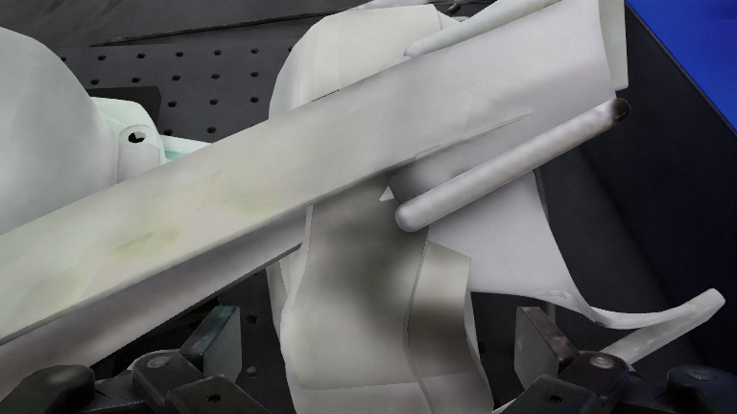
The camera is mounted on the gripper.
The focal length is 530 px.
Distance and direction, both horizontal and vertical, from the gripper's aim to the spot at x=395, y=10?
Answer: Right by 0.9 centimetres, then up by 11.1 centimetres.
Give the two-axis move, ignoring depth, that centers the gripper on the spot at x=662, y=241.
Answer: Right by 14.8 centimetres, then up by 0.3 centimetres.
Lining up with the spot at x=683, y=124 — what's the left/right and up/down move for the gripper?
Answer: Right by 14.4 centimetres, then up by 6.3 centimetres.
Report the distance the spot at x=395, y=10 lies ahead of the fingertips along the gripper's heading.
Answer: 6.7 centimetres.
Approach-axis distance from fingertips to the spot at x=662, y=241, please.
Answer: 9.5 centimetres.
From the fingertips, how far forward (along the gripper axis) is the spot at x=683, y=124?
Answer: 8.2 centimetres.
